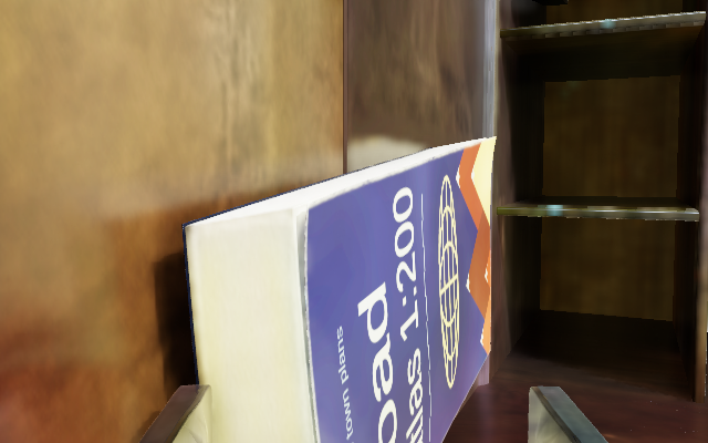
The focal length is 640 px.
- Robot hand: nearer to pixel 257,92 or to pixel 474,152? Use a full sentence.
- Looking at pixel 257,92 and pixel 474,152, the one closer to the robot's fingers is pixel 257,92.
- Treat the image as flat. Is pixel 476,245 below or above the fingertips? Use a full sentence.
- In the image, pixel 476,245 is above the fingertips.
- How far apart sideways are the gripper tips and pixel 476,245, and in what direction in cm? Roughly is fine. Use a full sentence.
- Centering the tool tip on pixel 476,245 calls for a sideways translation of 5 centimetres right.
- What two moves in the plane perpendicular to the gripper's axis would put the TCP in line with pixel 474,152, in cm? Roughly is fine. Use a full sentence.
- The in-plane displacement from the gripper axis to pixel 474,152 amounts to 5 centimetres right and 6 centimetres up.
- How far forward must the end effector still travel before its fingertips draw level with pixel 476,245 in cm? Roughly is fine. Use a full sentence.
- Measured along the approach axis, the fingertips are short of pixel 476,245 by 13 centimetres.
